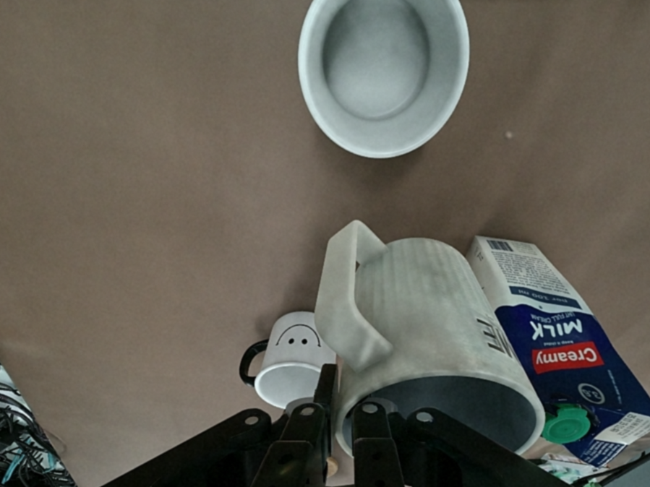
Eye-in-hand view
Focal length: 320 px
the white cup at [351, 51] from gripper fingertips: 0.244 m
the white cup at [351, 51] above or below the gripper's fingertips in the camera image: above
